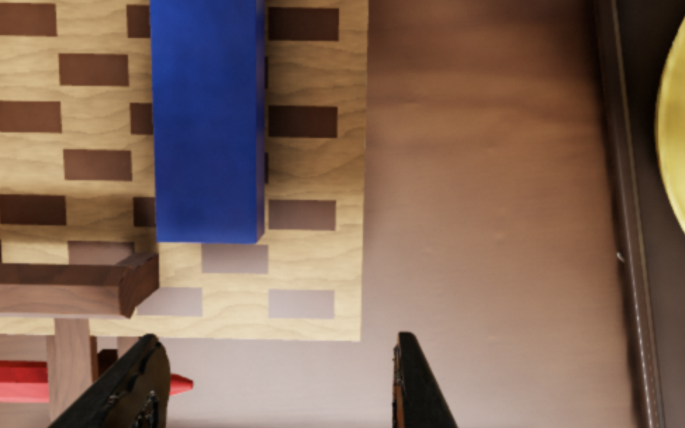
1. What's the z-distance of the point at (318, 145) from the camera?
Measured from the camera, the point at (318, 145) is 6.7in away.
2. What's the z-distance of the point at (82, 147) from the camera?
Measured from the camera, the point at (82, 147) is 6.8in away.
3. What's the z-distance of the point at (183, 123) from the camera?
Measured from the camera, the point at (183, 123) is 6.1in away.
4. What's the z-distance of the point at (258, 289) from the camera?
Measured from the camera, the point at (258, 289) is 7.0in away.
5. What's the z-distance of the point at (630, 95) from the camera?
Measured from the camera, the point at (630, 95) is 9.3in away.
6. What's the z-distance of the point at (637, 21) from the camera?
Measured from the camera, the point at (637, 21) is 9.1in away.
